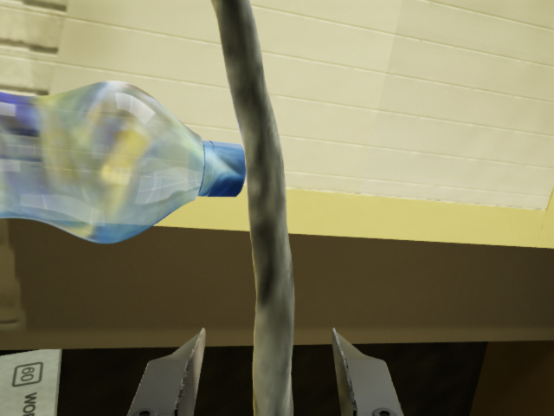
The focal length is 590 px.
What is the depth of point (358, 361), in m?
0.166
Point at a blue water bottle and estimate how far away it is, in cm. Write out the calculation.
Position in the image: (130, 161)
Endpoints: (102, 81), (102, 243)
Size in pixels = 243 - 81 = 162 px
Real size: about 7.4 cm
Distance from the camera = focal length * real size / size in pixels = 590 * 7.4 / 162 = 27.0 cm
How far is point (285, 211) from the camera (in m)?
0.202
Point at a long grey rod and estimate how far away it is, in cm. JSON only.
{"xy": [241, 42], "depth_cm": 20.4}
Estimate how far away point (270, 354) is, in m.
0.197
